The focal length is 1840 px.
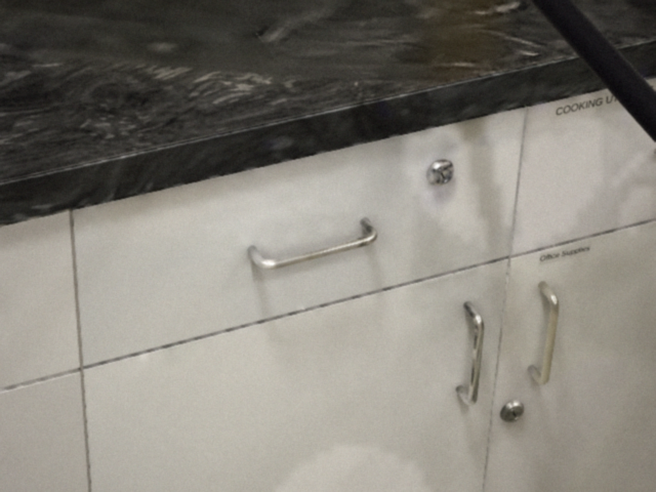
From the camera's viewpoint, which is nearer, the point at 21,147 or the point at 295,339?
the point at 21,147

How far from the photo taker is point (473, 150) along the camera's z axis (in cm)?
154.5

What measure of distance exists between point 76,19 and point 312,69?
21.0 cm

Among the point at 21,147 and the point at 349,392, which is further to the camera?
the point at 349,392

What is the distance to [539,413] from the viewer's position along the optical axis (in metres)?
1.783

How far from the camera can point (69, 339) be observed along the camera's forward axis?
4.852ft

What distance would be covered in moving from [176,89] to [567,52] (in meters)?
0.327

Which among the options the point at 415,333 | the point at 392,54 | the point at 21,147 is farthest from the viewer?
the point at 415,333

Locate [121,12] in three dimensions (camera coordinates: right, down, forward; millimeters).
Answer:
(-175, -197, 1555)

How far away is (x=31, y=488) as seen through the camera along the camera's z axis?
5.105 ft

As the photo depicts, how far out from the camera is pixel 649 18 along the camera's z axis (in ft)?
5.158

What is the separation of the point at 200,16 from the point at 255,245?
205 millimetres

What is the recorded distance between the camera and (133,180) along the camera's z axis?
1.406m

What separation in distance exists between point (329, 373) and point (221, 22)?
325mm

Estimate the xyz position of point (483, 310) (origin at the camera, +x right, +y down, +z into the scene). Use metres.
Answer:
(0.141, 0.058, 1.664)

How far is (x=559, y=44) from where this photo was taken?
5.033 feet

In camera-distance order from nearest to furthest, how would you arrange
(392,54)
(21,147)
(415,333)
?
1. (21,147)
2. (392,54)
3. (415,333)

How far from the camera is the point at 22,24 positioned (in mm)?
1535

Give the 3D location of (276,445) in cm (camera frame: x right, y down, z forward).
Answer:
(-4.7, 17.9, 165.2)

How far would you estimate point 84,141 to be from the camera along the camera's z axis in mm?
1399

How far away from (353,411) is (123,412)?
0.229 meters

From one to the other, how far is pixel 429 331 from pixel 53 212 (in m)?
0.403

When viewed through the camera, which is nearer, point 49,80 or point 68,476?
point 49,80
